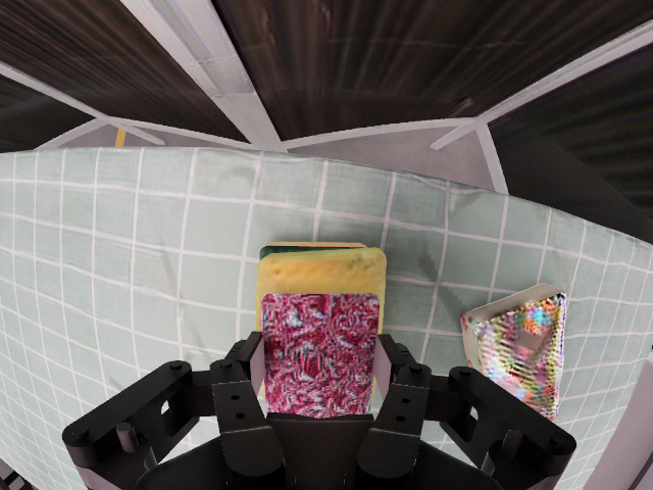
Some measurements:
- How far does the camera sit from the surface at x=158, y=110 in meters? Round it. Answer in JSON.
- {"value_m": 0.48}
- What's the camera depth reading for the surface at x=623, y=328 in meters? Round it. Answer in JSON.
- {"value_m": 0.22}
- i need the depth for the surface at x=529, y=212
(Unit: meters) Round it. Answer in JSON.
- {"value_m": 0.20}
